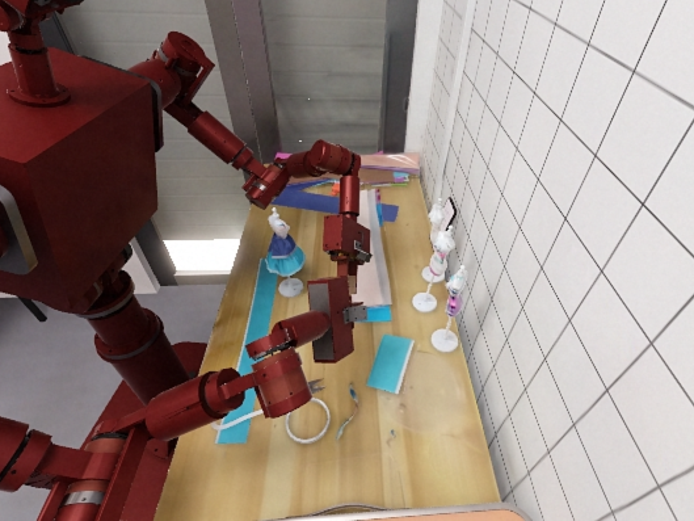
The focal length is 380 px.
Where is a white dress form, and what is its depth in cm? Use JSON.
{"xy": [290, 260], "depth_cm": 90.3}
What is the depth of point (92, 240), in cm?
64.1
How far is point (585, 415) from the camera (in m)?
0.495
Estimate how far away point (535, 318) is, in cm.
62.3
